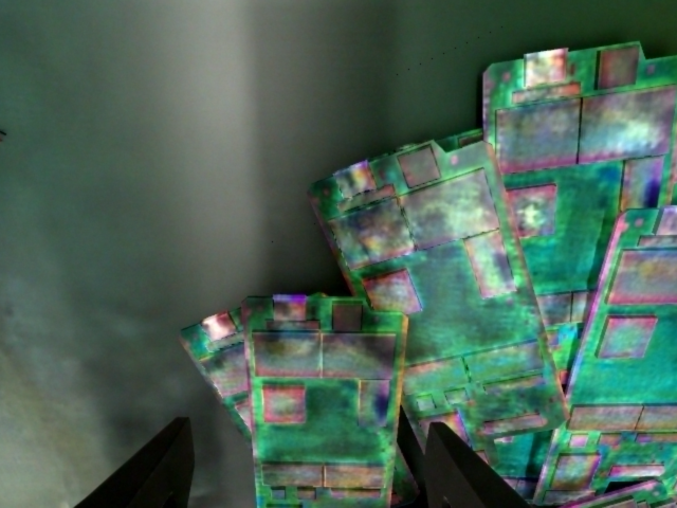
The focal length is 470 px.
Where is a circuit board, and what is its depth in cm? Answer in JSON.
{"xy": [340, 356], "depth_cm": 11.5}
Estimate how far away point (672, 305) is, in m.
0.107
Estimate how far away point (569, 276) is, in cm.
11.0
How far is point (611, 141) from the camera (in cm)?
9.6
